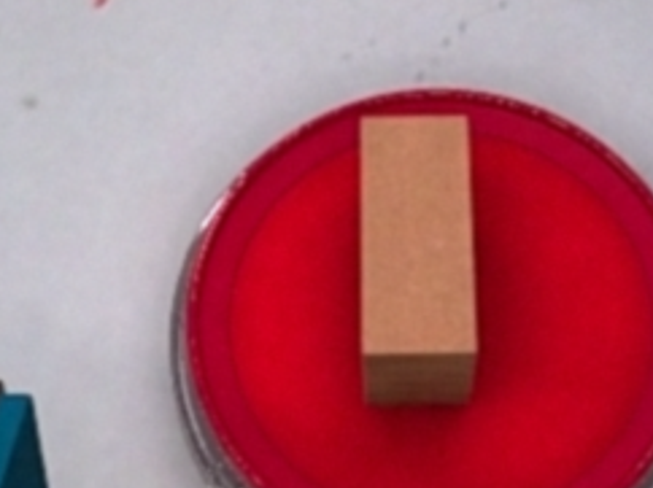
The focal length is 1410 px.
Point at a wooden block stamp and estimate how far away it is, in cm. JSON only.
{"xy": [419, 173], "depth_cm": 19.0}
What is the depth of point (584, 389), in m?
0.202
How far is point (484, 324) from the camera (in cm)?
20.6
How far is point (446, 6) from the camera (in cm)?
24.5
